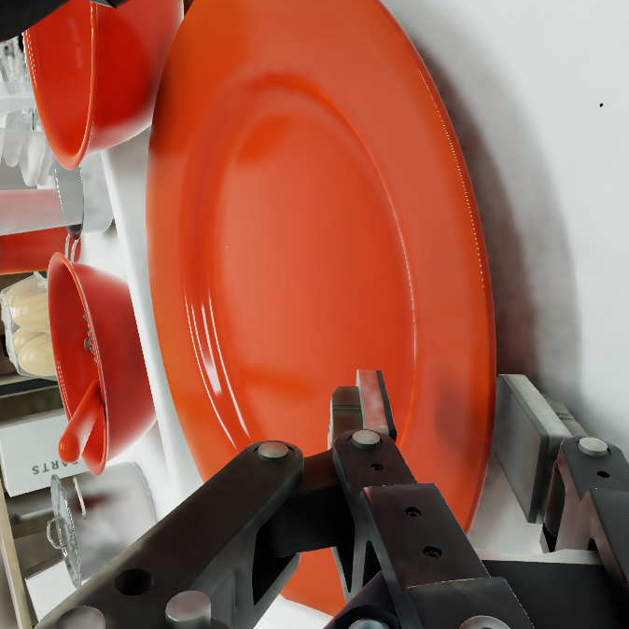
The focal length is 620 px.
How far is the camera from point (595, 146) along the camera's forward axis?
0.143 metres

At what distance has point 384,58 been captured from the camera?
168 millimetres

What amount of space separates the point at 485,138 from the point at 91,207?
15.19 inches

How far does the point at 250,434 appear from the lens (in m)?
0.314

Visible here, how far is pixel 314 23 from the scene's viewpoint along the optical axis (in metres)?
0.197

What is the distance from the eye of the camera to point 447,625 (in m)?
0.069

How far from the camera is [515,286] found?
168 millimetres

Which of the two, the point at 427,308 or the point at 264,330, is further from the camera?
the point at 264,330

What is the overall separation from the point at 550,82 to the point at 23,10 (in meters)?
0.117

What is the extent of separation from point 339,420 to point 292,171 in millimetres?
134

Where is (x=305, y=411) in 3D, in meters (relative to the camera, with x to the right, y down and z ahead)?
(-0.004, 0.042, 0.268)

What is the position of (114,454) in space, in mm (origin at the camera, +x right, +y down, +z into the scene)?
(-138, 97, 429)

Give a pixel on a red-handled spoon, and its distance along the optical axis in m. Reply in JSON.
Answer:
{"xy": [68, 448], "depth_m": 0.333}

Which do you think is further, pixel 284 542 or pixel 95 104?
pixel 95 104

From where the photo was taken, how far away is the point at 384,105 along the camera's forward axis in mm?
174

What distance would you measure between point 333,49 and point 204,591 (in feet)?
0.523

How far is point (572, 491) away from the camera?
0.111 metres
